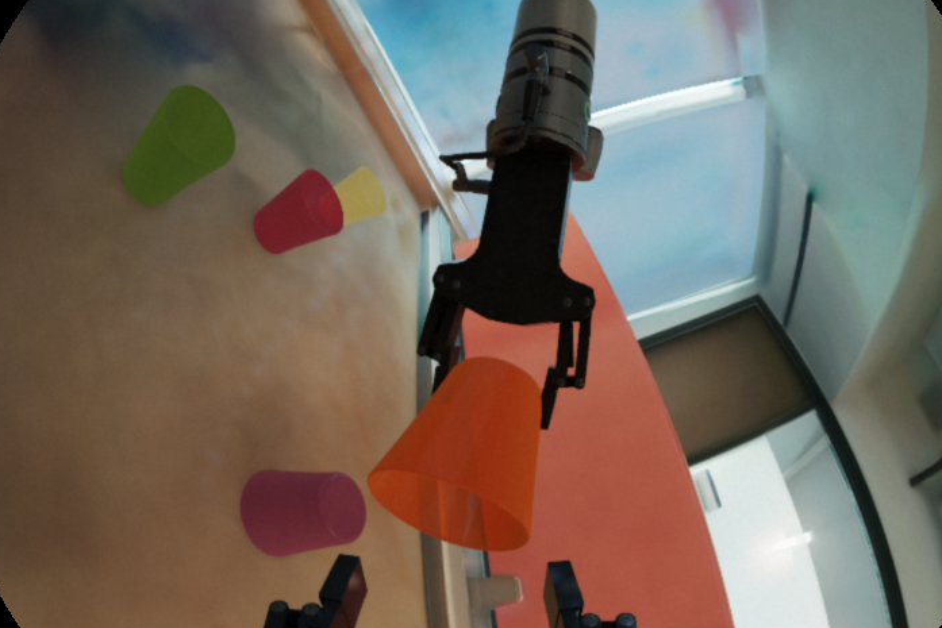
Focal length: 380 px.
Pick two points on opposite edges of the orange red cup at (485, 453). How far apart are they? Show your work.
Physical size: about 6.2 cm
Endpoints: (393, 445), (536, 458)
Size in pixels = sqrt((536 - 393)^2 + (458 - 445)^2) = 144 px
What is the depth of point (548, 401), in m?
0.193
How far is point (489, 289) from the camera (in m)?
0.200
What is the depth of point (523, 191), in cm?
19.7
